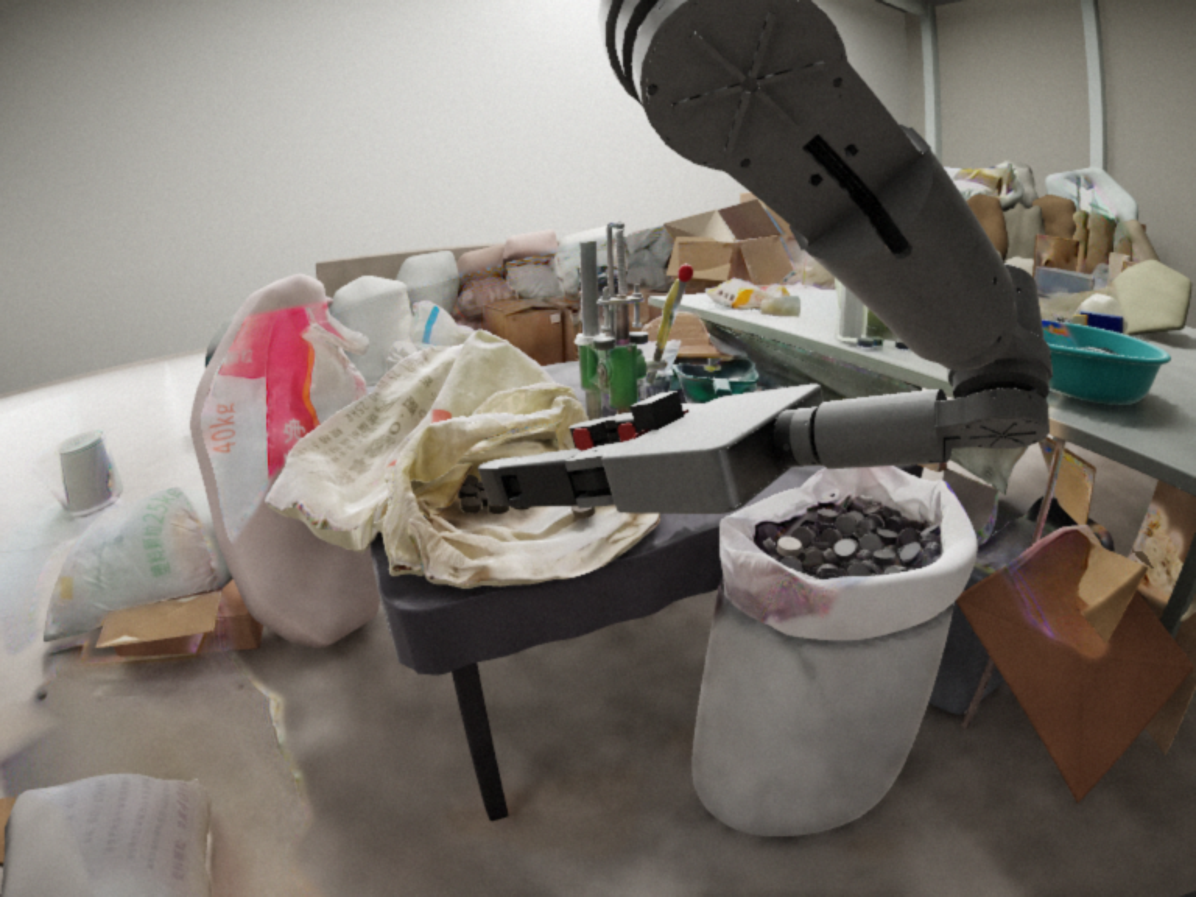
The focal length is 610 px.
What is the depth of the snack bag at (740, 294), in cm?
156.4
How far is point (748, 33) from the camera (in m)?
0.159
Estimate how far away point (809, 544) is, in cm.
85.9
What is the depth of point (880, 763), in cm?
79.9
